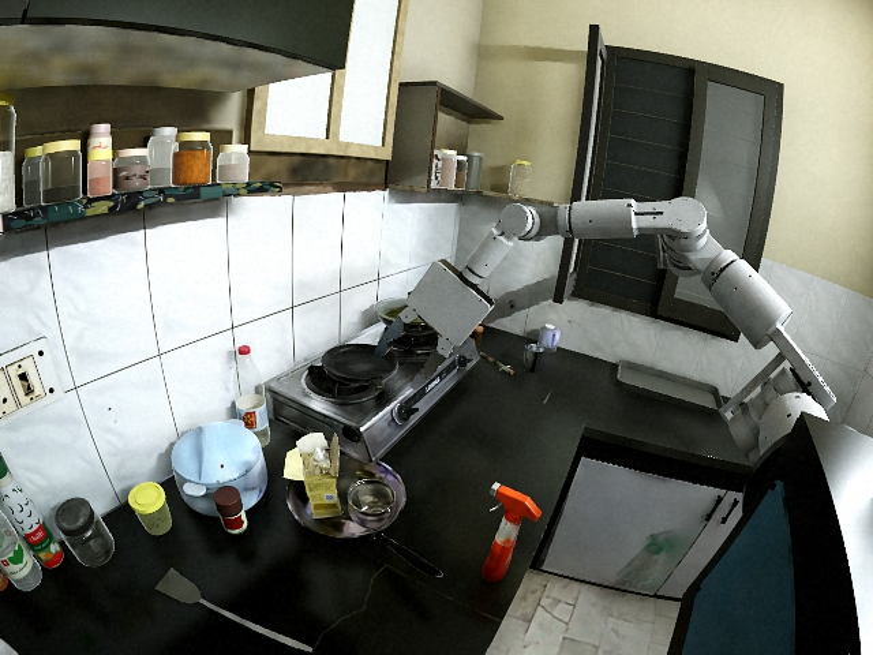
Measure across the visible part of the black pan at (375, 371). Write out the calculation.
Real span: about 19.1 cm
Edge pixels: (323, 354), (393, 372)
Span in the image = sqrt((393 - 323)^2 + (372 - 354)^2) = 72 px
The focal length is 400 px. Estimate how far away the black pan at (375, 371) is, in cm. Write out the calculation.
Depth = focal length * real span / span in the image = 400 * 19.1 / 72 = 106.1 cm
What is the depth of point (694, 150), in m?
1.189
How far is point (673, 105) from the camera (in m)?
1.206
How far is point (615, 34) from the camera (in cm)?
122.2
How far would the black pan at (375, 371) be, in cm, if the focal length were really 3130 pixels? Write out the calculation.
Depth = focal length * real span / span in the image = 3130 * 19.1 / 72 = 830.3 cm
